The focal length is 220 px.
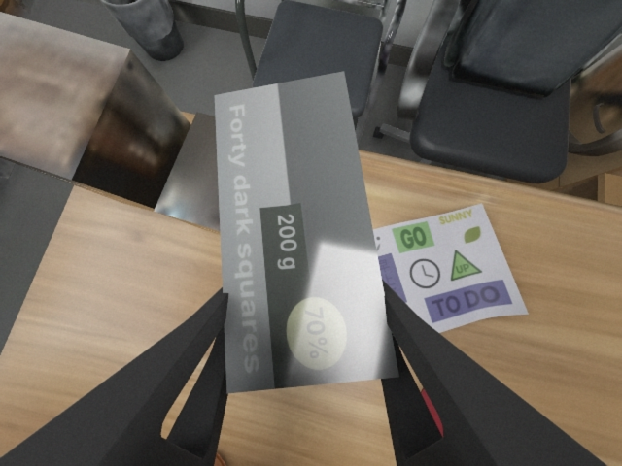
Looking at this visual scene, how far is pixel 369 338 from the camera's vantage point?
84 millimetres

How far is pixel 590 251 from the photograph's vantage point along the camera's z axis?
280mm

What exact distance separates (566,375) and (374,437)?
0.763 ft

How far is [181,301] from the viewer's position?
0.267 metres

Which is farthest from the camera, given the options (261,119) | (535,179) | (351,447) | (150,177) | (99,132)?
(535,179)

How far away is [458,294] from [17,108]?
1.378 ft

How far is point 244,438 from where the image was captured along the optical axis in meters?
0.243

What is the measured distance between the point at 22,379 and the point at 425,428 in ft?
1.367

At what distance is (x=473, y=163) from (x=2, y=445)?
1.038 metres

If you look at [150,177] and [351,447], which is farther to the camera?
[351,447]

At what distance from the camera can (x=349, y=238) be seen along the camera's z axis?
91 millimetres

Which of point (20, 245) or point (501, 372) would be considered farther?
point (20, 245)

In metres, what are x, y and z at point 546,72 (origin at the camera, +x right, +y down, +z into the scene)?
(0.665, -0.454, 0.625)

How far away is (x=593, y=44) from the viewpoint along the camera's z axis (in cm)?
55.6

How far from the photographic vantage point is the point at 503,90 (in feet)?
2.301

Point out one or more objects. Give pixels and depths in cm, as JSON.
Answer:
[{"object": "office chair", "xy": [529, 131], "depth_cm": 67.7}, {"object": "dark box", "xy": [282, 141], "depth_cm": 10.1}]

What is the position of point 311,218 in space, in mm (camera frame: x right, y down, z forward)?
(0, -6, 94)

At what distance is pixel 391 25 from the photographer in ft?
2.030
